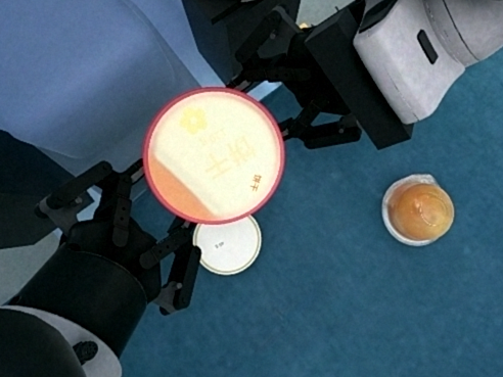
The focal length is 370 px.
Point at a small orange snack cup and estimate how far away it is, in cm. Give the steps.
Location: (418, 218)
Endpoints: (395, 182), (437, 238)
Size in pixels = sqrt((437 - 395)**2 + (238 - 182)**2) = 70 px
True size ~ 8.7 cm
Depth = focal length * true size / size in pixels = 370 * 8.7 / 70 = 46.0 cm
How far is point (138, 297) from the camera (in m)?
0.251
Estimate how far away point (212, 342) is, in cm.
44.2
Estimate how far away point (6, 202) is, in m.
0.512
